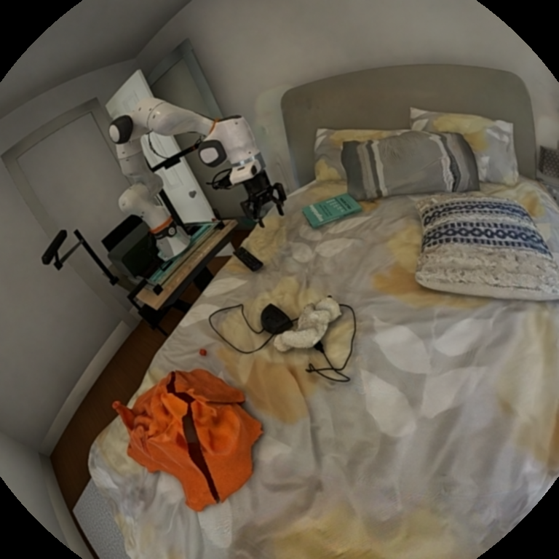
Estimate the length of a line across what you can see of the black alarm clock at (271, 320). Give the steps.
Real size ≈ 7.0 cm
Endpoints: (264, 328), (281, 310)
Size in pixels = sqrt((281 - 264)^2 + (328 - 310)^2) = 25 px
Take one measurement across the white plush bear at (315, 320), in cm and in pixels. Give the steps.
Real size ≈ 18.6 cm
Endpoints: (285, 351), (335, 300)
Size in pixels = sqrt((335 - 285)^2 + (351 - 300)^2) = 71 px
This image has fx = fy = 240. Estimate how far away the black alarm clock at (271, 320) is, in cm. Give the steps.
Depth = focal length * real size / size in pixels = 240 * 7.0 / 25 = 67.2 cm
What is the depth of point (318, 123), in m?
1.31
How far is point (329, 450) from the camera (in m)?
0.37
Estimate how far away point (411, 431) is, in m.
0.34
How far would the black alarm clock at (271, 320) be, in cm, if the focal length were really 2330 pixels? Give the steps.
Depth = focal length * real size / size in pixels = 2330 * 7.0 / 25 = 652.4 cm
